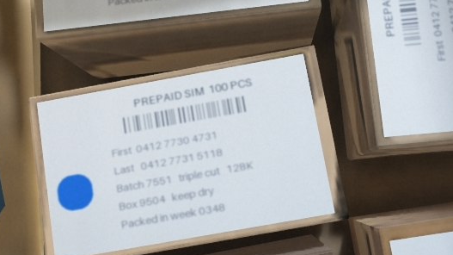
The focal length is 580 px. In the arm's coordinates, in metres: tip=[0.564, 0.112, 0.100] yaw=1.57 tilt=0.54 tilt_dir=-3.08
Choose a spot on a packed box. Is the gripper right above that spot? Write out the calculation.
Packed box: at (143, 154)
Spot straight below the gripper: (256, 157)
Error right in the image ≈ -0.032 m
Error up in the image ≈ 0.001 m
Image right, in the arm's axes = (cos(yaw), sin(yaw)) = (cos(1.57), sin(1.57)) = (0.001, 1.000)
Image up, in the arm's axes = (-sin(yaw), cos(yaw)) = (-1.000, 0.001)
Move = error right · image right + error up · image up = -0.032 · (0.001, 1.000) + 0.001 · (-1.000, 0.001) = (-0.001, -0.032) m
Target = tip + move = (0.564, 0.112) + (-0.001, -0.032) = (0.563, 0.080) m
Length of the move = √((-0.001)² + (-0.032)²) = 0.032 m
Lined up (within 0.02 m)? 0.032 ≥ 0.02, so no
